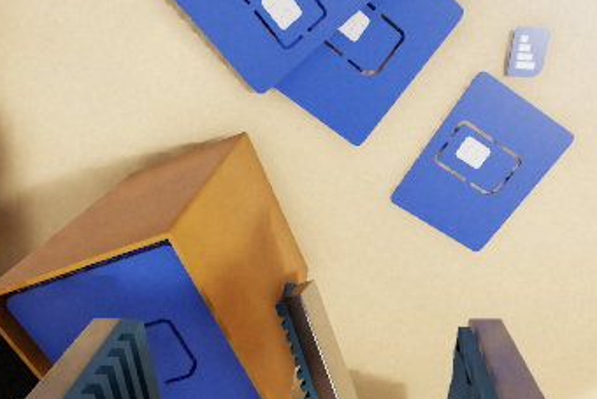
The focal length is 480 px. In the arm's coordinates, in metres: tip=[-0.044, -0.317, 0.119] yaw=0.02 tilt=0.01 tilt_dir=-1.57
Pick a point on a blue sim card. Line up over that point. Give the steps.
Blue sim card: pixel (534, 148)
Going straight down, the gripper lands at: (323, 184)
Error right in the image ≈ 0.076 m
Error up in the image ≈ 0.013 m
Image right, in the arm's axes = (cos(yaw), sin(yaw)) = (cos(0.02), sin(0.02)) = (1.000, 0.020)
Image up, in the arm's axes = (-sin(yaw), cos(yaw)) = (-0.020, 1.000)
Move = error right * image right + error up * image up = 0.076 * (1.000, 0.020) + 0.013 * (-0.020, 1.000) = (0.076, 0.015) m
Goal = tip + move = (-0.044, -0.317) + (0.076, 0.015) = (0.032, -0.302) m
Length of the move = sqrt(0.076^2 + 0.015^2) = 0.077 m
Lined up already (within 0.02 m)? 0.077 >= 0.02, so no
